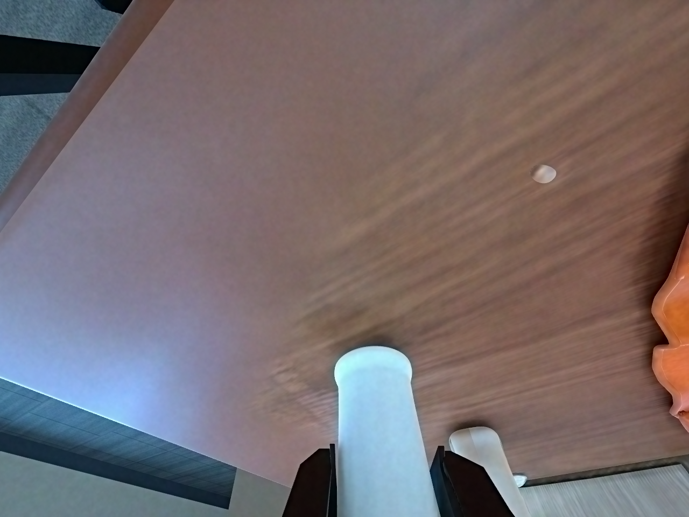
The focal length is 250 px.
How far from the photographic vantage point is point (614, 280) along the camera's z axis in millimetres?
85

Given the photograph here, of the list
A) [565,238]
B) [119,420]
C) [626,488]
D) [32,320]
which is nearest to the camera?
[565,238]

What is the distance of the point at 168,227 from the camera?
0.074 meters

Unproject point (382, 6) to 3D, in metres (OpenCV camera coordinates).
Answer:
(0.007, -0.046, 0.047)

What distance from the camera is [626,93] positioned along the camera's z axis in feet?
0.179

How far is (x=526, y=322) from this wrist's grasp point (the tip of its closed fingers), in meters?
0.074

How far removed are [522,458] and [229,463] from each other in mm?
213

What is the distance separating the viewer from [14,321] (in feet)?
0.320

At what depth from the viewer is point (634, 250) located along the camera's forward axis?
7.8 centimetres

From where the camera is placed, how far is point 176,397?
13.1 centimetres

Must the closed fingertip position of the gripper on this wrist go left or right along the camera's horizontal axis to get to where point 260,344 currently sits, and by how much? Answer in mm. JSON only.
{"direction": "left", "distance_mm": 46}

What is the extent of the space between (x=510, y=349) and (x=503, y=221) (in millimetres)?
65

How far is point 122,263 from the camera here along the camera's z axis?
81 mm

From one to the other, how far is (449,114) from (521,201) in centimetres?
3.2

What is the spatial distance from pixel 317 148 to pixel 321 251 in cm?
3.0

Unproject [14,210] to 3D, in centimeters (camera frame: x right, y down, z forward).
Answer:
(-9.3, -1.3, 7.1)

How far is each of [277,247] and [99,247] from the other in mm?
54

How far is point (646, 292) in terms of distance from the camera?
0.088 meters

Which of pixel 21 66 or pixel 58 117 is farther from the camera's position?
pixel 21 66

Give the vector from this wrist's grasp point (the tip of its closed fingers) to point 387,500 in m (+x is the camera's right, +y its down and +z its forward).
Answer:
(-0.001, -0.012, -0.021)

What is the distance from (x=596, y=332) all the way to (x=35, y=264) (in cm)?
20.2

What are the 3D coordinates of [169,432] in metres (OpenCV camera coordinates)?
(-0.108, 0.107, 0.157)

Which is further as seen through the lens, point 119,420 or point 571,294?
point 119,420

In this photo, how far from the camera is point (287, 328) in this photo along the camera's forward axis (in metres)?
0.099

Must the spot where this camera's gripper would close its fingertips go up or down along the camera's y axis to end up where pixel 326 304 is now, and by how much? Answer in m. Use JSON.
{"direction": "up", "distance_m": 0.049}

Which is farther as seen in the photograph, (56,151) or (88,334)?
(88,334)

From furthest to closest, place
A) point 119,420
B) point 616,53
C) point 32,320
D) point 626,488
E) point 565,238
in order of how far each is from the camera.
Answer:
point 626,488 > point 119,420 > point 32,320 > point 565,238 > point 616,53
